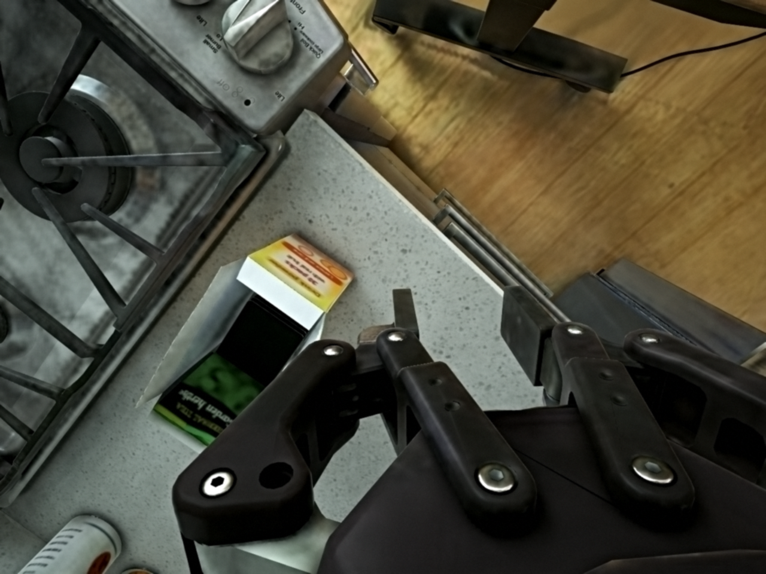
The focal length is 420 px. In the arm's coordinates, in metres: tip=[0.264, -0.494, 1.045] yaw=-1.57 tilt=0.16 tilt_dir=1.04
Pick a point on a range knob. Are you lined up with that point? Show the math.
Range knob: at (243, 31)
Where the gripper would land: (434, 178)
Offset right in the picture ≈ -0.141 m
Offset up in the picture ≈ 0.148 m
Picture right, in the arm's axes = (cos(yaw), sin(yaw)) = (cos(-1.57), sin(-1.57)) = (0.001, -1.000)
Picture up, in the arm's axes = (-sin(yaw), cos(yaw)) = (1.000, 0.001)
Move = offset right × picture right + offset up × picture up = -0.141 × (0.001, -1.000) + 0.148 × (1.000, 0.001) = (0.148, 0.141) m
Target = tip + move = (0.264, -0.494) + (0.148, 0.141) = (0.412, -0.353) m
Length of the move = √(0.148² + 0.141²) = 0.204 m
Lined up (within 0.02 m)? 0.204 ≥ 0.02, so no
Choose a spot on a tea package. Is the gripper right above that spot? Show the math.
Tea package: at (175, 412)
Where the gripper would land: (434, 178)
Offset right in the picture ≈ -0.200 m
Offset up in the picture ≈ -0.119 m
Picture right, in the arm's axes = (cos(yaw), sin(yaw)) = (cos(-1.57), sin(-1.57)) = (0.001, -1.000)
Picture up, in the arm's axes = (-sin(yaw), cos(yaw)) = (1.000, 0.001)
Move = offset right × picture right + offset up × picture up = -0.200 × (0.001, -1.000) + (-0.119) × (1.000, 0.001) = (-0.119, 0.200) m
Target = tip + move = (0.264, -0.494) + (-0.119, 0.200) = (0.145, -0.294) m
Length of the move = √((-0.119)² + 0.200²) = 0.233 m
Lined up (within 0.02 m)? 0.233 ≥ 0.02, so no
